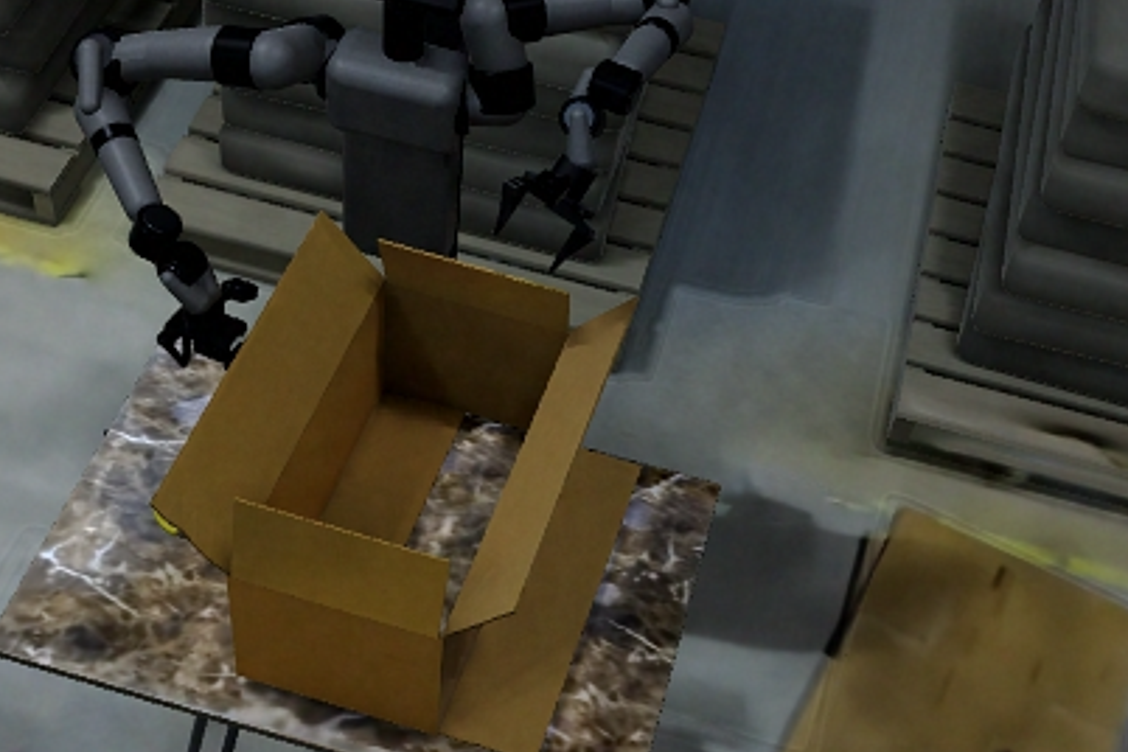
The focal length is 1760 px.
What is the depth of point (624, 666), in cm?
250.0
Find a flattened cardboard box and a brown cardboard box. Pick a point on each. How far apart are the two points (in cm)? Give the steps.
Flattened cardboard box: pixel (997, 742), depth ≈ 335.3 cm
Brown cardboard box: pixel (321, 371), depth ≈ 242.5 cm
Offset across the image ≈ 133.6 cm
Depth offset = 335.3 − 242.5 = 92.8 cm
Straight-line distance = √(offset across the image² + depth offset²) = √(133.6² + 92.8²) = 162.7 cm
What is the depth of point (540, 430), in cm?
239.0
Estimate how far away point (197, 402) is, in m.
2.71
